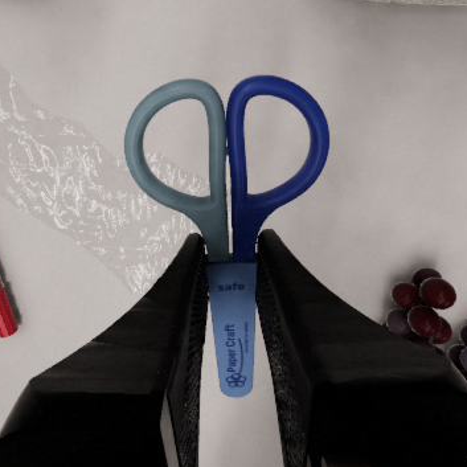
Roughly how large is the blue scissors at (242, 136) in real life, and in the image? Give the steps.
Physical size ≈ 5.0 cm
Edge pixels: (168, 207), (298, 84)
Size in pixels = √((298 − 168)² + (207 − 84)²) = 179 px
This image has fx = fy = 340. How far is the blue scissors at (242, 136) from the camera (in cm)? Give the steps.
Distance from the camera = focal length × physical size ÷ size in pixels = 340 × 5.0 ÷ 179 = 9.5 cm
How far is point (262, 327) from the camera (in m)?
0.104
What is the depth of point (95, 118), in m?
0.230
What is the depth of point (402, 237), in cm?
25.2
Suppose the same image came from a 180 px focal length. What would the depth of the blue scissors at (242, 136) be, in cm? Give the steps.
Distance from the camera = focal length × physical size ÷ size in pixels = 180 × 5.0 ÷ 179 = 5.0 cm
